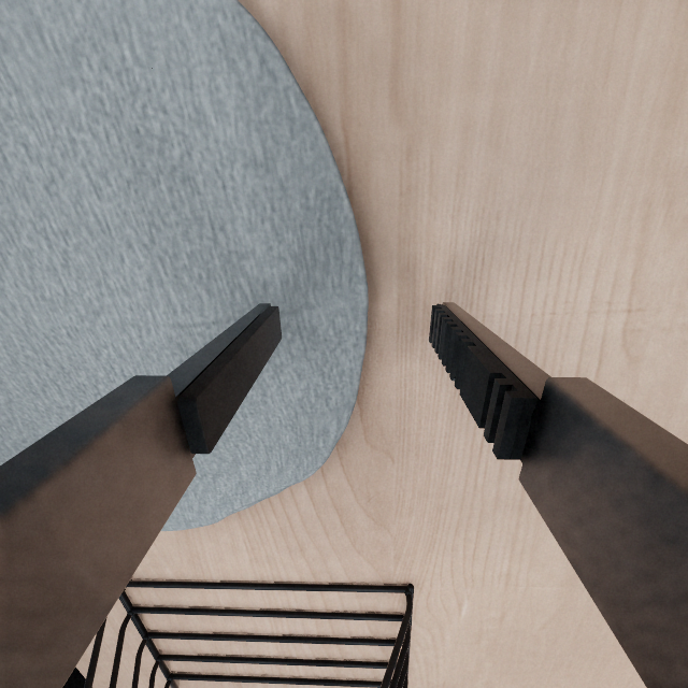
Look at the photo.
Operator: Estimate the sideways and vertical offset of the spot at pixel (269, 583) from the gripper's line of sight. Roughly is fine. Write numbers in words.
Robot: left: five centimetres / down: eighteen centimetres
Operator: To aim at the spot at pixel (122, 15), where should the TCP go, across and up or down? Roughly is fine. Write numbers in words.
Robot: left: six centimetres / up: eight centimetres
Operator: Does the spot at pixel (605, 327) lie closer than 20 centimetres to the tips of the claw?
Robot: yes
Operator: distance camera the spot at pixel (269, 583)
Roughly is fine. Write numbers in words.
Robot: nineteen centimetres
